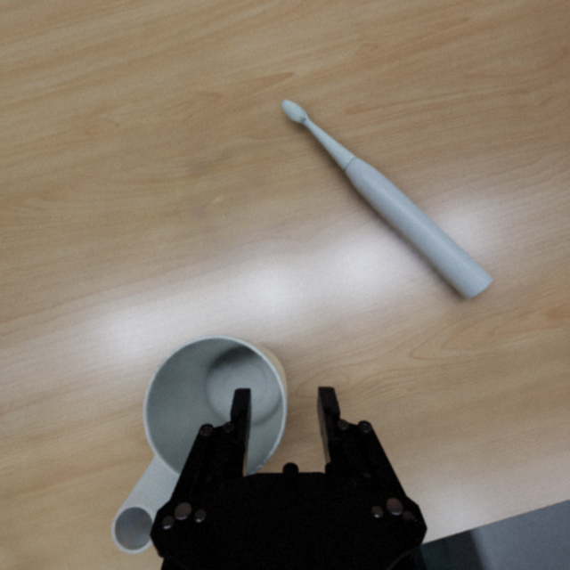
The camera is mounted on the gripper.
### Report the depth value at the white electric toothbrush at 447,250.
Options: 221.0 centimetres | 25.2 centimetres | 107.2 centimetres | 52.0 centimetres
25.2 centimetres

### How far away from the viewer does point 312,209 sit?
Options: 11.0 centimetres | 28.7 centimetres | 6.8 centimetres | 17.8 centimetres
28.7 centimetres

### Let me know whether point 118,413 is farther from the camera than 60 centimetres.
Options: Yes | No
No

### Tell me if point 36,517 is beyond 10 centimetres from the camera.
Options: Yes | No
Yes

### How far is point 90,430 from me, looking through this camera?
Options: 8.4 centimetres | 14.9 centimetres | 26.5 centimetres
26.5 centimetres

